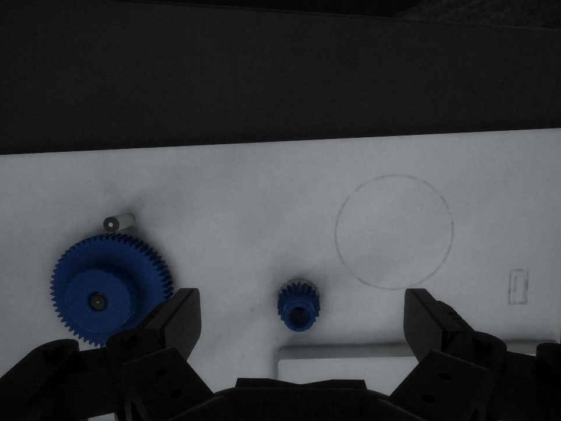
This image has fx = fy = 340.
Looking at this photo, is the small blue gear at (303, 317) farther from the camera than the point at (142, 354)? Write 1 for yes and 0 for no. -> 1
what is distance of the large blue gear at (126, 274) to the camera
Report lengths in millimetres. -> about 177 mm
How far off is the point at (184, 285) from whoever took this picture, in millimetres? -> about 190 mm
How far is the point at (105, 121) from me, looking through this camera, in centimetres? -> about 18.7 cm
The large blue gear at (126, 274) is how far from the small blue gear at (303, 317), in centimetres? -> about 9.4 cm
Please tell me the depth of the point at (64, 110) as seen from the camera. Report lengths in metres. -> about 0.187 m
